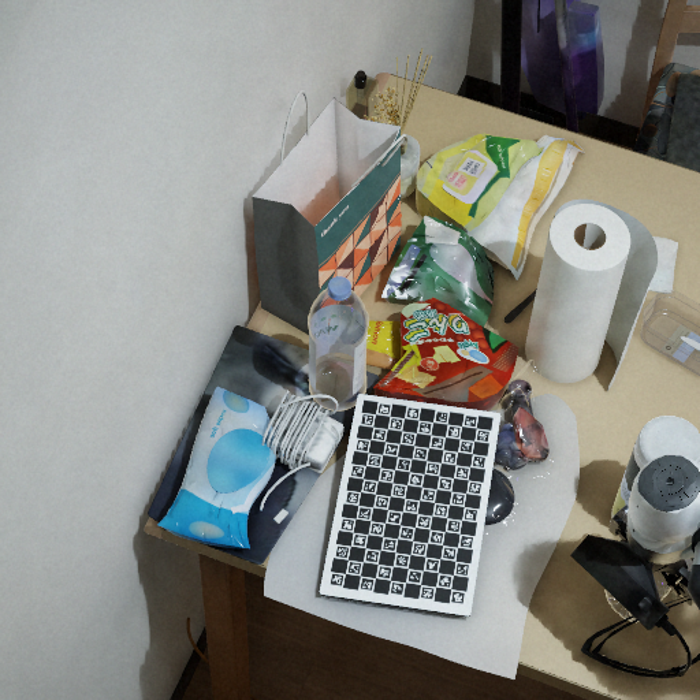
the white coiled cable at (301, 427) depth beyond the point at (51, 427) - 1.6 feet
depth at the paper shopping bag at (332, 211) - 7.4 feet
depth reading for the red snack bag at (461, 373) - 7.8 feet
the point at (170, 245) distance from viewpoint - 6.7 feet
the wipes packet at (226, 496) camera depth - 7.5 feet
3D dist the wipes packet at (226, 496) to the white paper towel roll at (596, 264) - 1.9 feet
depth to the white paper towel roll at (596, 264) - 7.2 feet
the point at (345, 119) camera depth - 7.8 feet
